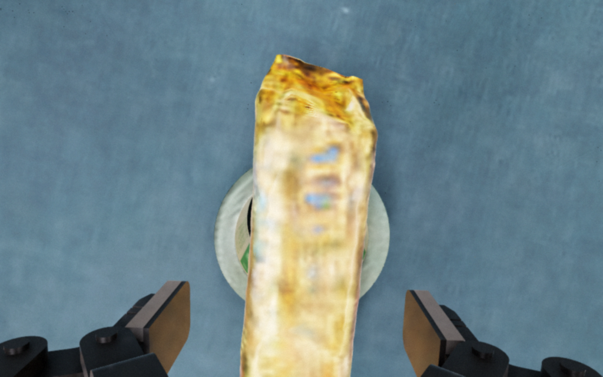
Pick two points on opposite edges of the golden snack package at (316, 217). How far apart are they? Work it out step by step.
True size ≈ 5.2 cm
Edges: (250, 214), (366, 221)
Size in pixels = √((366 − 250)² + (221 − 214)²) = 116 px
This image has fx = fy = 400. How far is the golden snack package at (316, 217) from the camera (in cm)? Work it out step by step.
Distance = focal length × true size / size in pixels = 400 × 5.2 / 116 = 17.9 cm
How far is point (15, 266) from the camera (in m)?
0.284
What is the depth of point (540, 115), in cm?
25.8
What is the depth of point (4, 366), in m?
0.088
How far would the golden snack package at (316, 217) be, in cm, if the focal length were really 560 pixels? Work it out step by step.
Distance = focal length × true size / size in pixels = 560 × 5.2 / 116 = 25.1 cm
